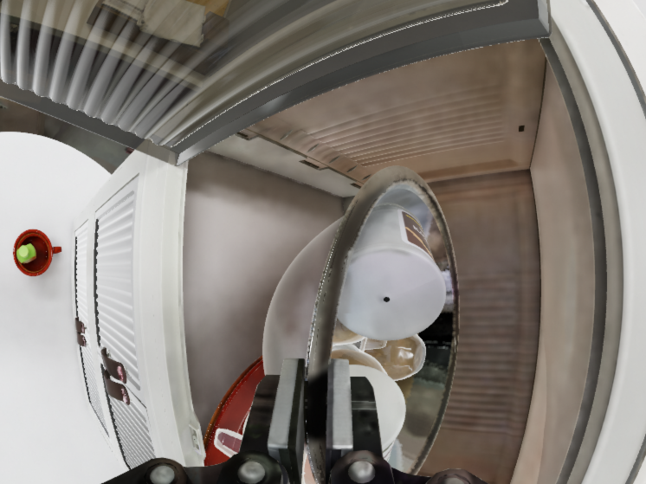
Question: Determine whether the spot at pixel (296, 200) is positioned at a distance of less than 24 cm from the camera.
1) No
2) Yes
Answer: 1

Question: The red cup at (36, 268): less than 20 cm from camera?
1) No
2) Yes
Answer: 1

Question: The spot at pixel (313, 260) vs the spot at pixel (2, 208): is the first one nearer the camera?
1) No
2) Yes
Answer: 2

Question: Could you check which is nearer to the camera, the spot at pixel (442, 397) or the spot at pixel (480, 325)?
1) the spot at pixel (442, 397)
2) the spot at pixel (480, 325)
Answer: 1

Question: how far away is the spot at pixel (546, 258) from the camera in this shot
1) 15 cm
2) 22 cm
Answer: 2

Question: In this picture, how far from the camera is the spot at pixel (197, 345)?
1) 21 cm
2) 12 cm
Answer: 1

